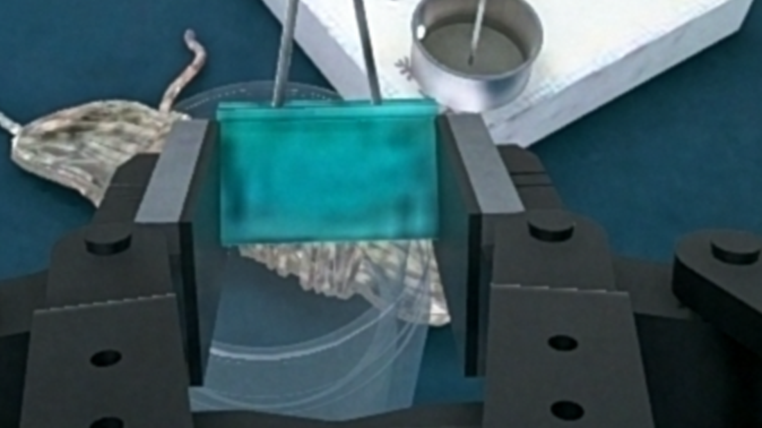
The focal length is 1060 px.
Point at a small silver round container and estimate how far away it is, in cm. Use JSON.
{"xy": [492, 54], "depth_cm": 41.6}
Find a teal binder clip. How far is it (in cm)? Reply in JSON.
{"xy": [346, 190], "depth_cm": 15.2}
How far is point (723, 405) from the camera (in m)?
0.11
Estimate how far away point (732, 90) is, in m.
0.46
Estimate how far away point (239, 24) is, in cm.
46.8
